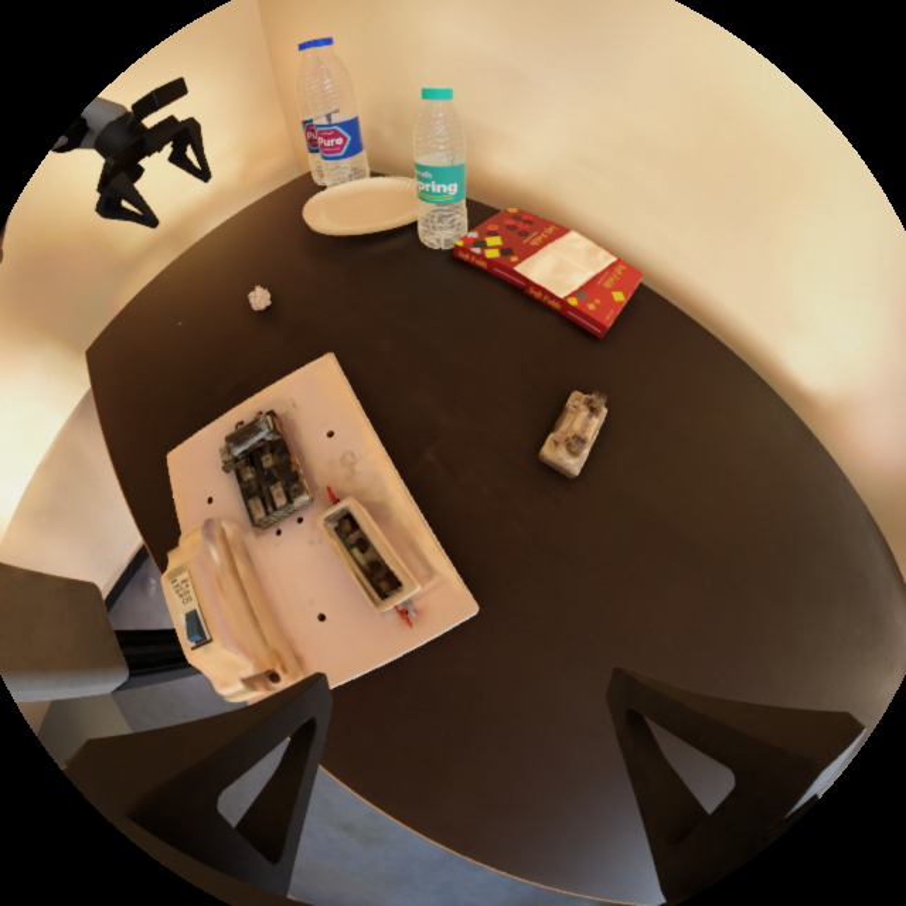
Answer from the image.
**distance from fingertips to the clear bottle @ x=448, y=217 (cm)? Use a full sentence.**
The separation between the fingertips and the clear bottle @ x=448, y=217 measures 43.4 cm.

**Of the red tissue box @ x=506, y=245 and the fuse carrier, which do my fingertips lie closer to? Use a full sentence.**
Comparing the red tissue box @ x=506, y=245 with the fuse carrier, the fingertips are nearer to the fuse carrier.

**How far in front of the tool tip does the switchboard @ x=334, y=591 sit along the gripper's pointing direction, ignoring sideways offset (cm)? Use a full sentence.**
Along where the gripper points, the separation between its tips and the switchboard is 12.2 cm.

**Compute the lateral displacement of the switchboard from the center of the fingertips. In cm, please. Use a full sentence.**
The off-center distance of the switchboard from the gripper centerline is 8.5 cm left.

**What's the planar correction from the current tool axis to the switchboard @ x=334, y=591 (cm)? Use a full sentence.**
In the gripper frame, pointing the fingers straight at the switchboard @ x=334, y=591 calls for a shift of 8.5 cm left and 3.0 cm down.

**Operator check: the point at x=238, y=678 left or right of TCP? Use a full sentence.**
For alignment with the point at x=238, y=678, the direction of travel is left.

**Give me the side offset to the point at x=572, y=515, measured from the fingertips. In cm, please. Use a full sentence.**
The lateral move that lines the hand up with the point at x=572, y=515 is 9.2 cm right.

